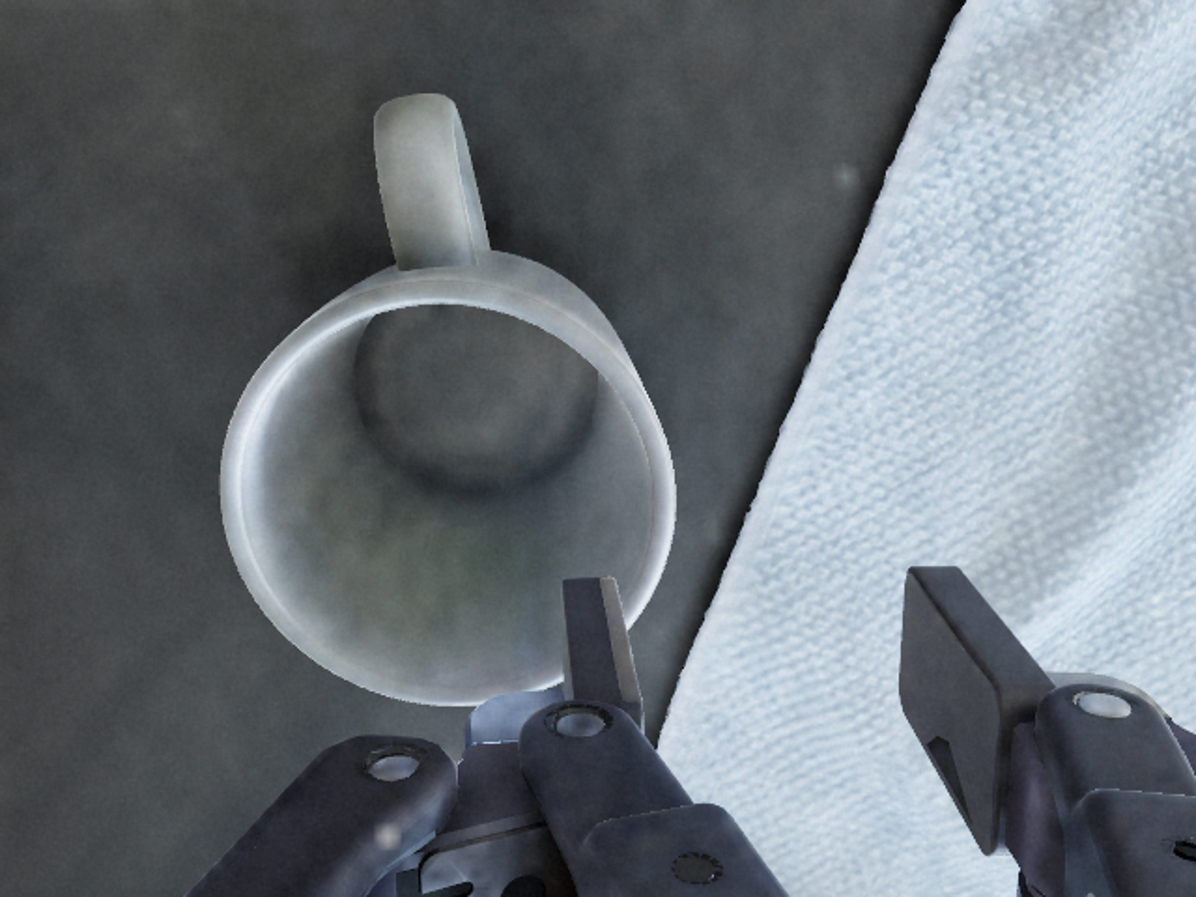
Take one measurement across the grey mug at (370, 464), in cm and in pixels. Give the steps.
Actual size ≈ 9.0 cm
Edge pixels: (235, 560), (596, 305)
Size in pixels = sqrt((596 - 235)^2 + (560 - 305)^2) = 442 px
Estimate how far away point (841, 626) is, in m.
0.361
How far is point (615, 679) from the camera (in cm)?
13.6
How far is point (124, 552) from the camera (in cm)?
36.0
